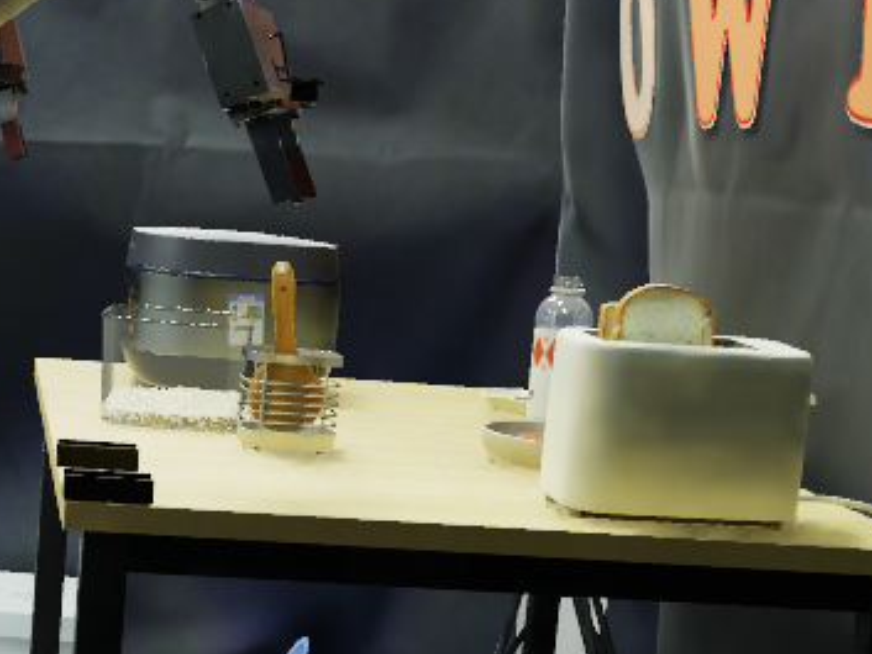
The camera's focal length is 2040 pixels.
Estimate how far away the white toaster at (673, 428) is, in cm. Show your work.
Actual span ≈ 23.1 cm
Edges: (546, 421), (804, 436)
Span in pixels = √((804 − 546)² + (436 − 421)²) = 258 px
Distance from the camera = focal length × actual span ÷ span in pixels = 2040 × 23.1 ÷ 258 = 182.7 cm
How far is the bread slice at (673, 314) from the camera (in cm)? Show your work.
Actual span ≈ 9.1 cm
Edges: (615, 311), (713, 317)
Span in pixels = √((713 − 615)² + (317 − 311)²) = 98 px
Distance from the camera = focal length × actual span ÷ span in pixels = 2040 × 9.1 ÷ 98 = 189.4 cm
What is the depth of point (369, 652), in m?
3.512
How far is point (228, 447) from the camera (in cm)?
211.6
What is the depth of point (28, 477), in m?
3.324
